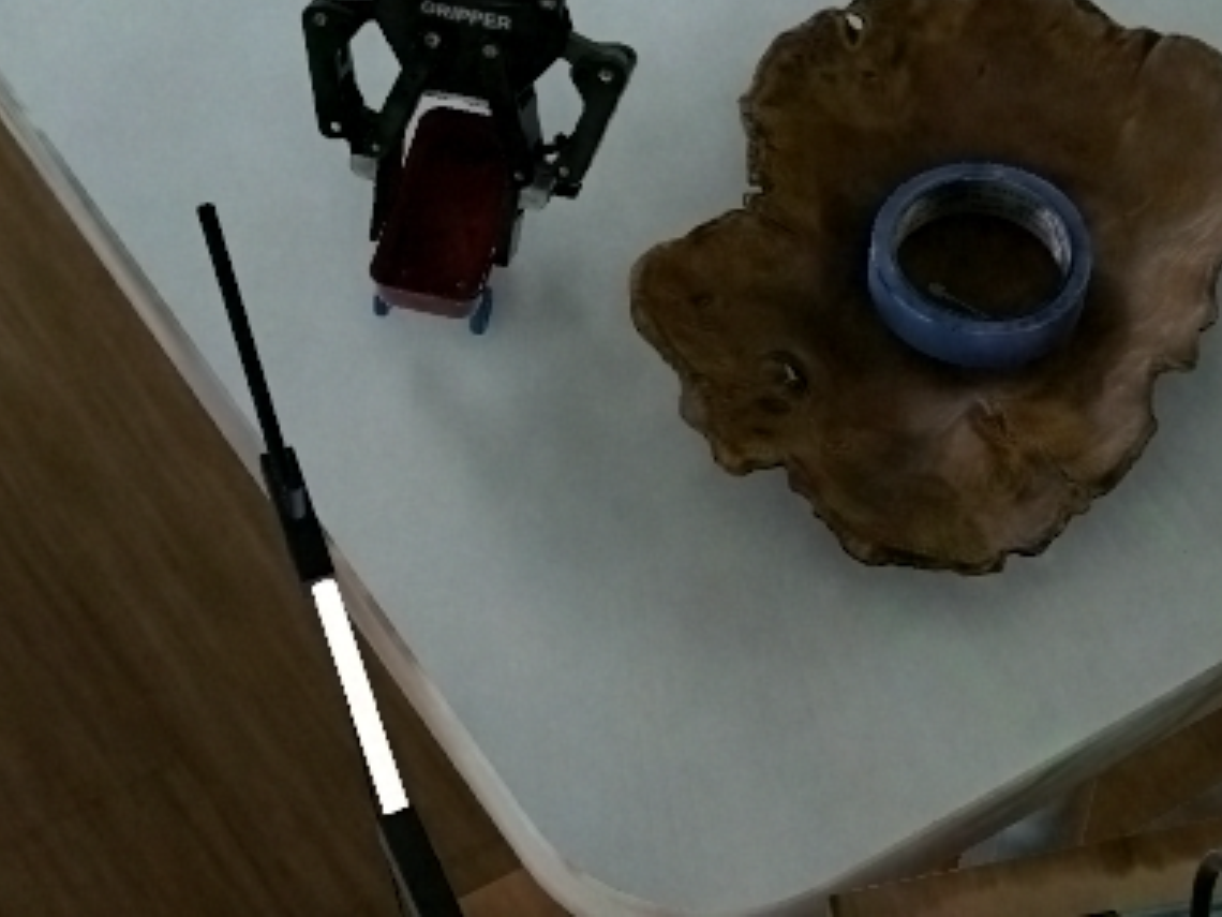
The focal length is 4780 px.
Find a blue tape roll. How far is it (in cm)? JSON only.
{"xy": [982, 336], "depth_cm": 202.4}
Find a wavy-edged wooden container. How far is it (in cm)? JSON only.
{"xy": [779, 271], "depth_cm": 205.0}
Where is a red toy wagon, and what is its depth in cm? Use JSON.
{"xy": [455, 255], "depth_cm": 204.0}
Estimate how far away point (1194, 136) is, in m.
2.101
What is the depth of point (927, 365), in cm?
204.8
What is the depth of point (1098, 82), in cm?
211.8
